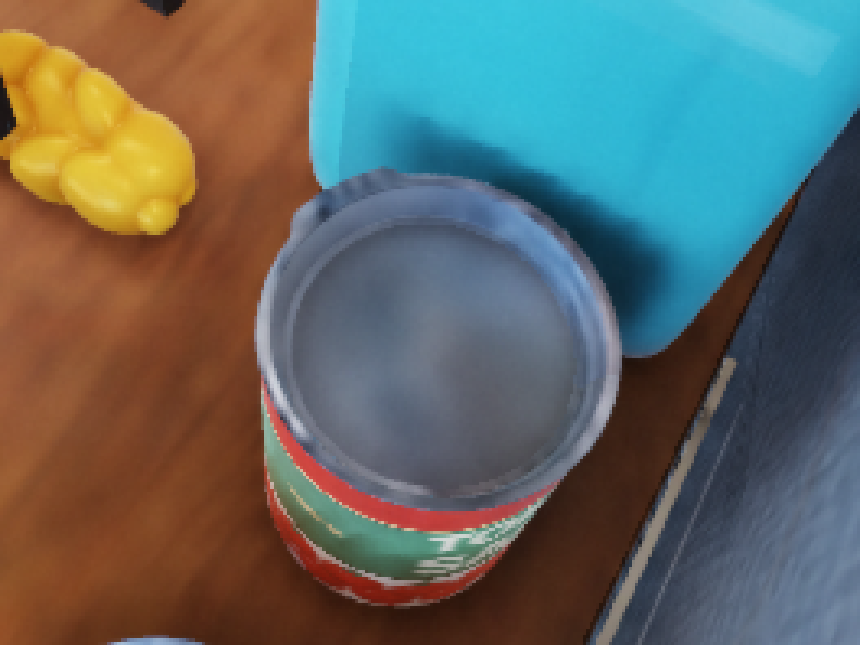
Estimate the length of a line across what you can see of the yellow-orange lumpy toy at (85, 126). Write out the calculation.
Real size ~ 3.9 cm
Edge pixels: (40, 198), (114, 81)
Apparent size = sqrt((114 - 40)**2 + (198 - 81)**2) = 138 px
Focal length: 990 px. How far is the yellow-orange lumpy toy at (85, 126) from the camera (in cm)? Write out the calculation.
Distance from the camera = focal length * real size / apparent size = 990 * 3.9 / 138 = 28.0 cm
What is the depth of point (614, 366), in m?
0.18
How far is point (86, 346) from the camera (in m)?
0.26
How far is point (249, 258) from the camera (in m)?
0.28
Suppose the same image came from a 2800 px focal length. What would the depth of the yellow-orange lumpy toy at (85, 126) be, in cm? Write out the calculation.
Distance from the camera = focal length * real size / apparent size = 2800 * 3.9 / 138 = 79.1 cm
